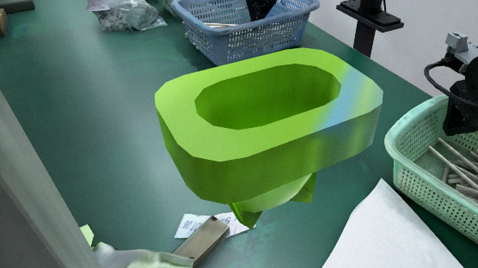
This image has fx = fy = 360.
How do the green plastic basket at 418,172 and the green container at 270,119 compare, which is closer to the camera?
green container

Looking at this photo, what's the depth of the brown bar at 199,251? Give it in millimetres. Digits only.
442

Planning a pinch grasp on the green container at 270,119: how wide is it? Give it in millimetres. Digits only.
93

